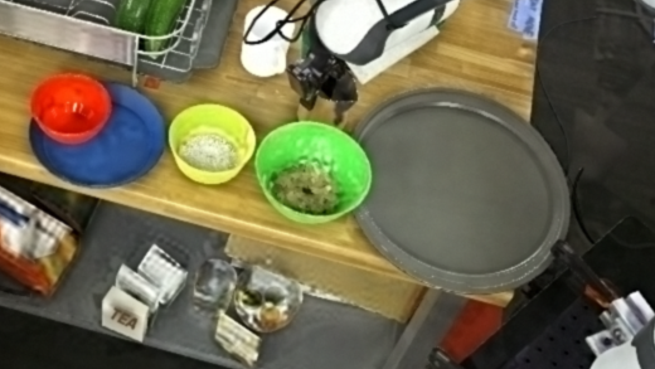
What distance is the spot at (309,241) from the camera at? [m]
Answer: roughly 1.38m
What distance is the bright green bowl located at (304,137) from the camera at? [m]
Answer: roughly 1.42m
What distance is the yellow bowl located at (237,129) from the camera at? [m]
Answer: roughly 1.43m
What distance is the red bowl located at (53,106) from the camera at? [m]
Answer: roughly 1.40m
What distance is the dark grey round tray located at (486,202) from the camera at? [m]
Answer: roughly 1.47m
